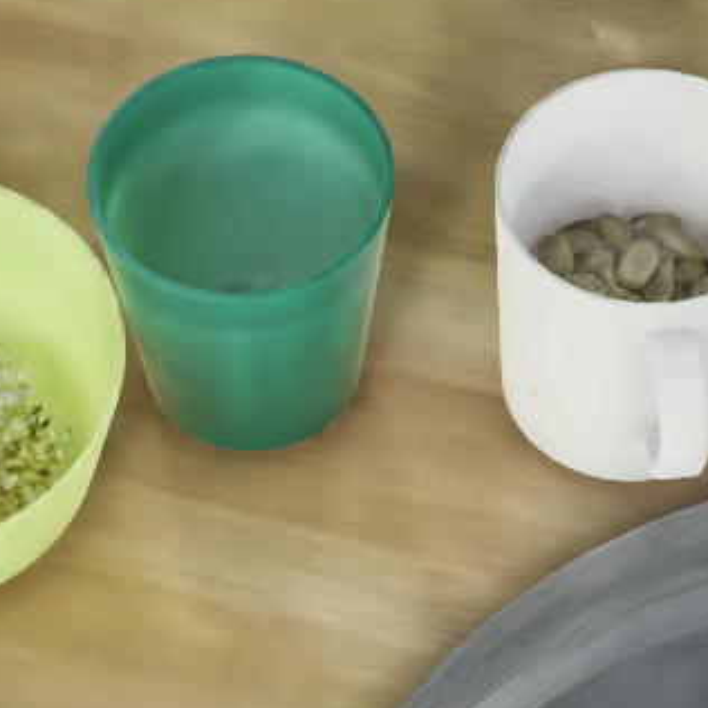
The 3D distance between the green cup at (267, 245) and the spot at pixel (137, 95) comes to 73 millimeters.
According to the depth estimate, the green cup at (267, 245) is 789 millimeters from the camera.
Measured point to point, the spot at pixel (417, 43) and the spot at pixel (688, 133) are 128 millimeters apart.
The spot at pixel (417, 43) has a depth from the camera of 851 millimeters.
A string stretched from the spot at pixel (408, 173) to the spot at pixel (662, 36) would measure 87 millimeters.
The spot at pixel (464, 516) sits 759 millimeters from the camera.
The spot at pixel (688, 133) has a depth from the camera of 747 millimeters.
